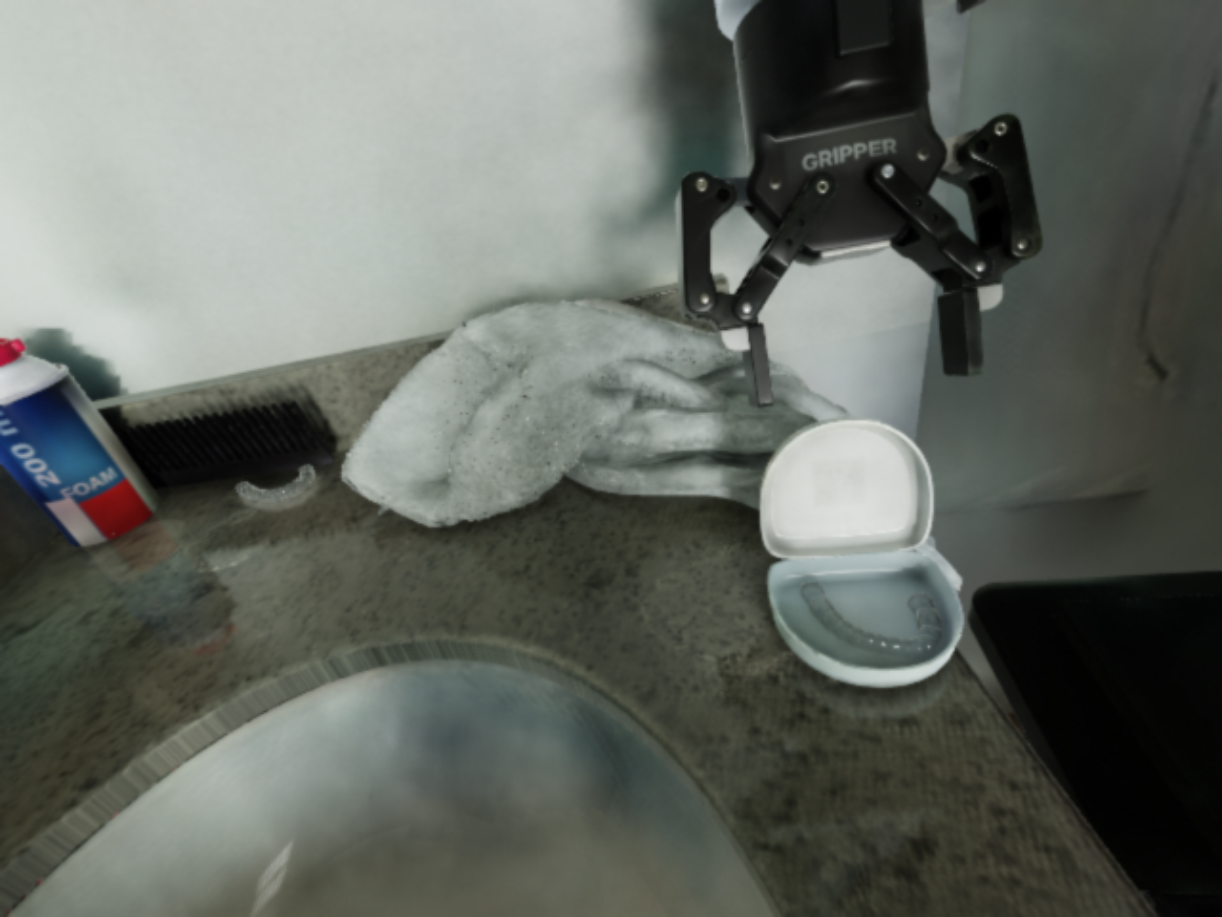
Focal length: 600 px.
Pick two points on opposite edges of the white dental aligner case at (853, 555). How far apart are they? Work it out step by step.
Actual size ≈ 12.0 cm
Endpoints: (822, 420), (884, 687)
Apparent size = sqrt((884 - 822)^2 + (687 - 420)^2) = 274 px
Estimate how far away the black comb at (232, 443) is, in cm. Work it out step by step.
Actual size ≈ 14.7 cm
Endpoints: (139, 458), (316, 431)
Apparent size = sqrt((316 - 139)^2 + (458 - 431)^2) = 179 px
Depth = focal length * actual size / apparent size = 600 * 14.7 / 179 = 49.3 cm
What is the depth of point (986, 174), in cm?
25.5
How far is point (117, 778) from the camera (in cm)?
27.6
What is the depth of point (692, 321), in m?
0.48
